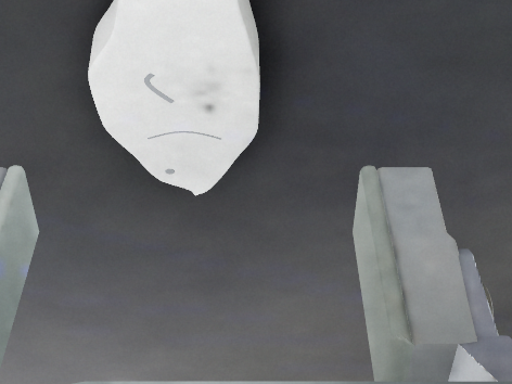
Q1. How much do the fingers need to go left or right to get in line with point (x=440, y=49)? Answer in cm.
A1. right: 5.2

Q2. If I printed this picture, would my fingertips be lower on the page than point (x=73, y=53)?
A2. yes

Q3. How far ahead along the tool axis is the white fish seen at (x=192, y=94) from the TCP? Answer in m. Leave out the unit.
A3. 0.029

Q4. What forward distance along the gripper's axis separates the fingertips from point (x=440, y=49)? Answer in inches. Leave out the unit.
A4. 1.6

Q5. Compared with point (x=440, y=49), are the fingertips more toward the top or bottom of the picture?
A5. bottom

